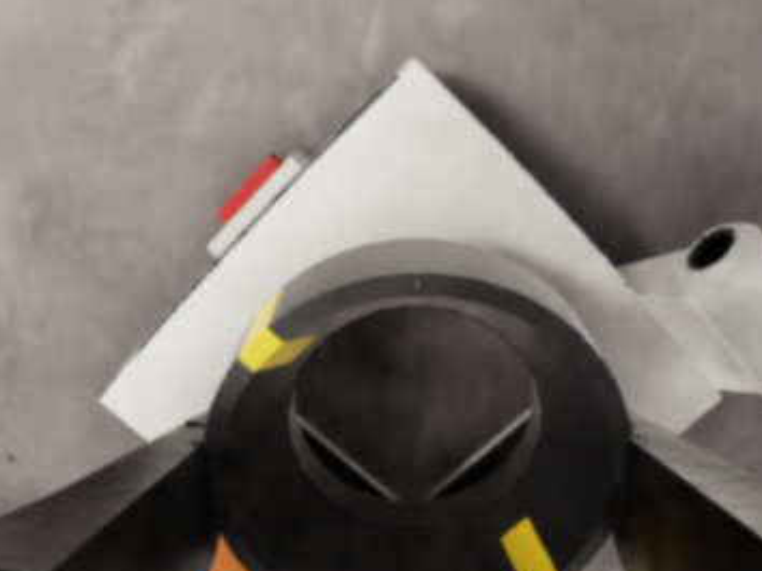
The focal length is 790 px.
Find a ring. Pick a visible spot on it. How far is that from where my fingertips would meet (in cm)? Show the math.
Where the fingertips would meet: at (416, 449), depth ≈ 12.4 cm
Ring: at (474, 533), depth ≈ 13.1 cm
Forward = object depth − fingertip depth = 13.1 − 12.4 = 0.7 cm
Right of the fingertips ≈ 1.0 cm
Down from the fingertips ≈ 1.5 cm
Total distance = √(forward² + right² + down²) = √(0.7² + 1.0² + 1.5²) = 1.9 cm
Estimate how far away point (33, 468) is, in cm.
17.8
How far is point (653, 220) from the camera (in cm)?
15.4
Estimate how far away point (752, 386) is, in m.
0.125
